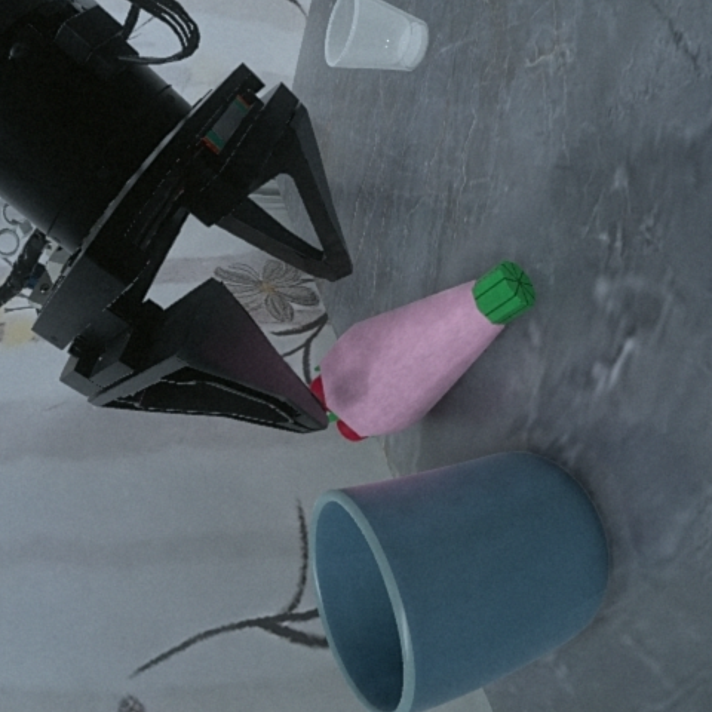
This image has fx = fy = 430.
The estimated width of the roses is 4.0 cm.
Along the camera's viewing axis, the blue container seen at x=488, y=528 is 9.7 cm out.
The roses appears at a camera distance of 16.3 cm.
